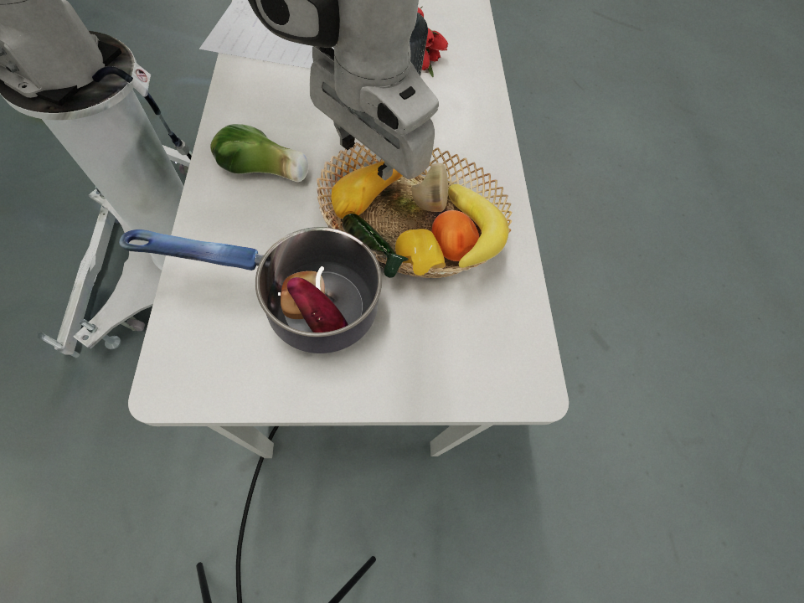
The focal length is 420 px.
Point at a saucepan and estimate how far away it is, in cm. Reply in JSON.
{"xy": [312, 250], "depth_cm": 62.4}
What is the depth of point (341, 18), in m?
0.42
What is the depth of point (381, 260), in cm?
61.5
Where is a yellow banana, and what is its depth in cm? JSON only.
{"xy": [491, 235], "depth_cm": 59.4}
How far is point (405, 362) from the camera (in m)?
0.60
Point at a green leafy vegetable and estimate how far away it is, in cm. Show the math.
Pixel: (262, 156)
Opposite edges: (210, 145), (306, 157)
Size in pixels = sqrt((306 - 210)^2 + (157 - 145)^2) = 97 px
Actual size ≈ 16.6 cm
Distance = focal length * actual size / size in pixels = 420 * 16.6 / 97 = 71.9 cm
